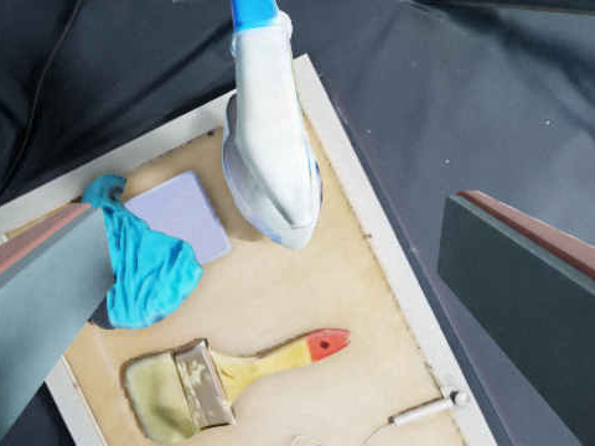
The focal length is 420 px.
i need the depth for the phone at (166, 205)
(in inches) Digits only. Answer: 12.5
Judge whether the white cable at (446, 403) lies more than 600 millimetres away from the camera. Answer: no
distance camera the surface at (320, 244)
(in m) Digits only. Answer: 0.334
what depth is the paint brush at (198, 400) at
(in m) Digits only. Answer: 0.313
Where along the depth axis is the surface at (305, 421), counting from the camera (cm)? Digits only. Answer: 33.5
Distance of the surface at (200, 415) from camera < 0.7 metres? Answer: yes
